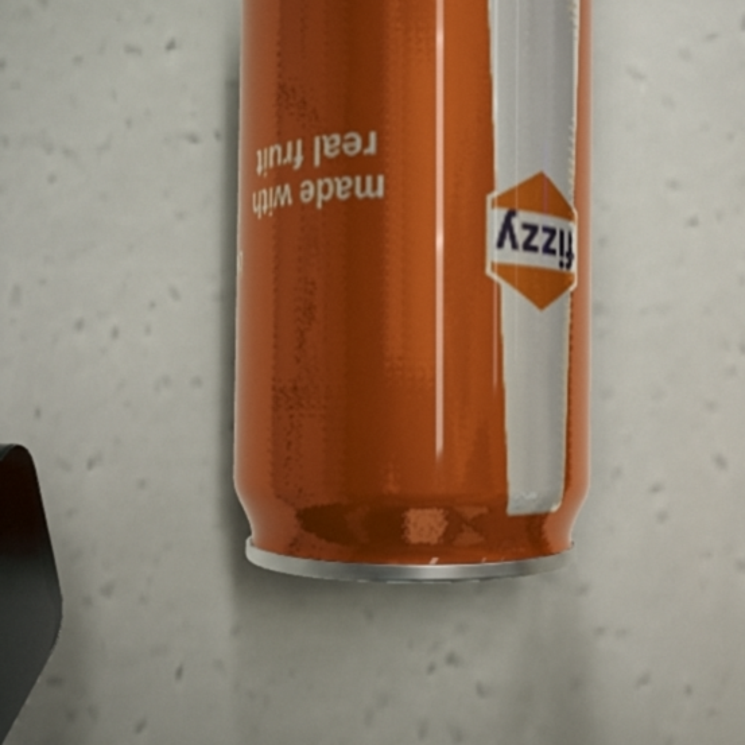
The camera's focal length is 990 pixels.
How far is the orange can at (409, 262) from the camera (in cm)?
14.8
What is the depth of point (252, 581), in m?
0.191
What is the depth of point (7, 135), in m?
0.193
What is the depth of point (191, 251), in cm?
19.2
